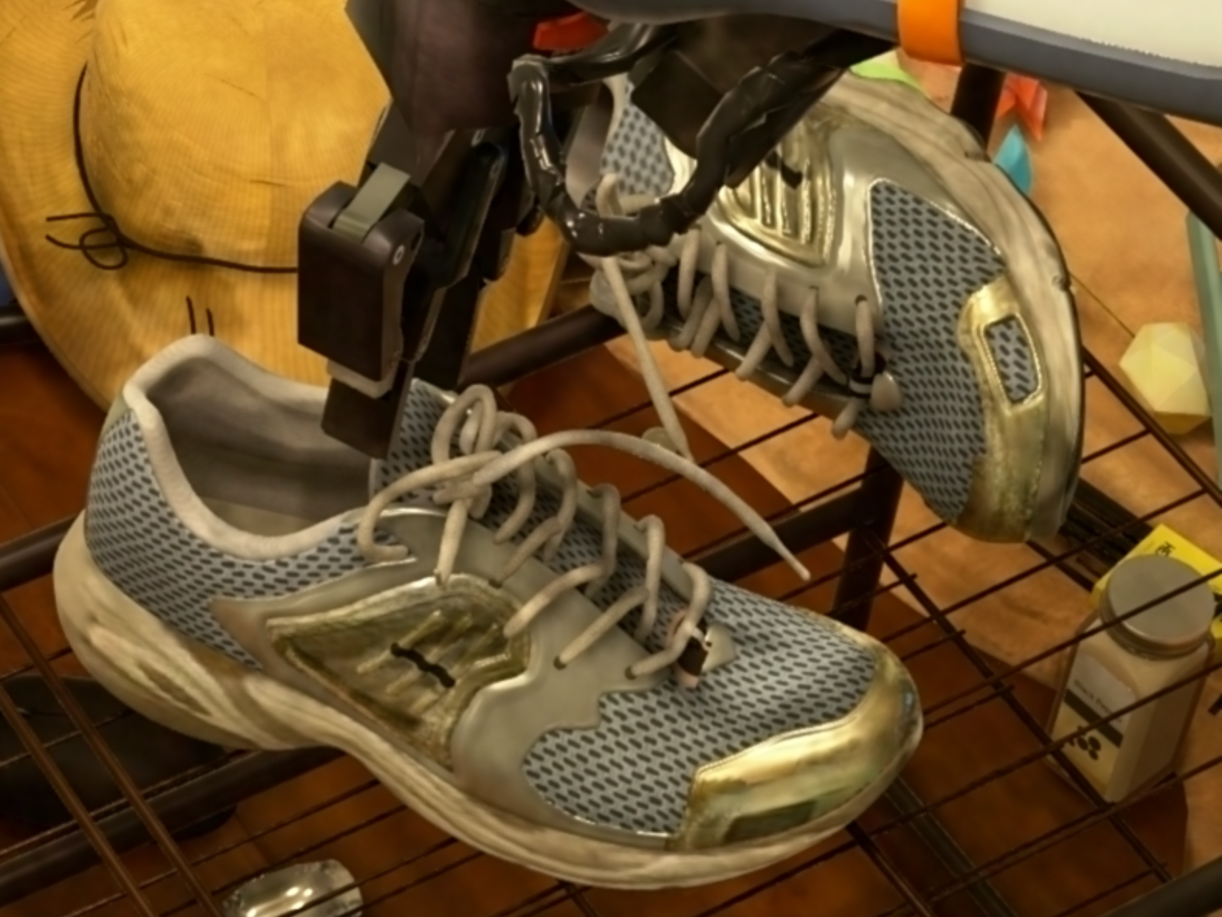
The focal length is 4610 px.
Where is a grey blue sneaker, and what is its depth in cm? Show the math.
Pixel: (461, 609)
Edge pixels: (93, 461), (896, 776)
Size in the image = sqrt((896 - 93)^2 + (776 - 461)^2) = 863 px
Physical size: about 25.6 cm
Distance = focal length * physical size / size in the image = 4610 * 25.6 / 863 = 136.8 cm
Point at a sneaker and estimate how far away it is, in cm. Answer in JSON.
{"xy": [873, 249], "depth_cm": 146.8}
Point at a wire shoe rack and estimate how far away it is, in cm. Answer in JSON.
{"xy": [248, 775], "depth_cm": 161.9}
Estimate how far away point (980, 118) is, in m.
1.59
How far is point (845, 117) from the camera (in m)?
1.50
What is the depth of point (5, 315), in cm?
193.6
